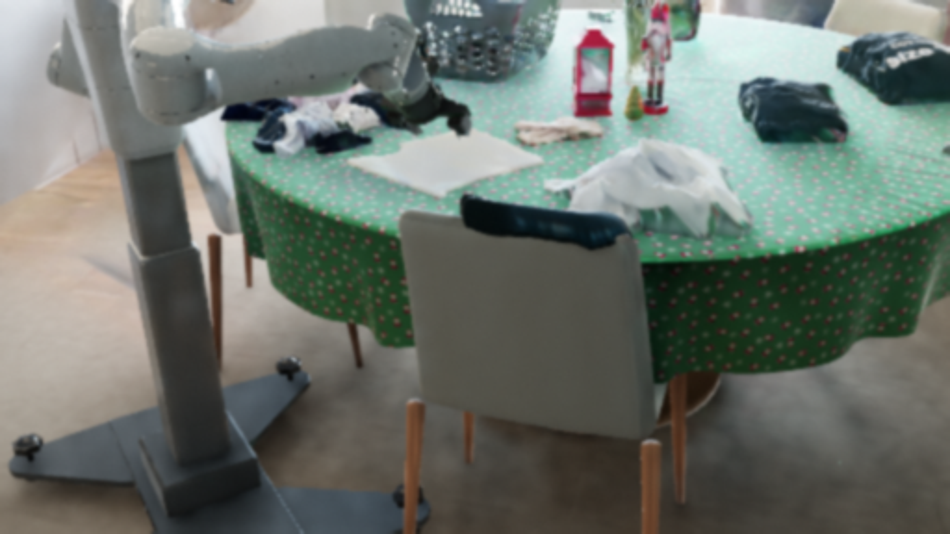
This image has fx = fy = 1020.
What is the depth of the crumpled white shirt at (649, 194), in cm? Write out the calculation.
Real size: about 16.6 cm
Endpoints: (645, 231), (656, 139)
Apparent size = sqrt((656 - 645)^2 + (231 - 139)^2) = 93 px
Distance = focal length * real size / apparent size = 1020 * 16.6 / 93 = 182.1 cm
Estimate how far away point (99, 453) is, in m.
2.359
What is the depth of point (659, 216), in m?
1.711
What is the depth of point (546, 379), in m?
1.752
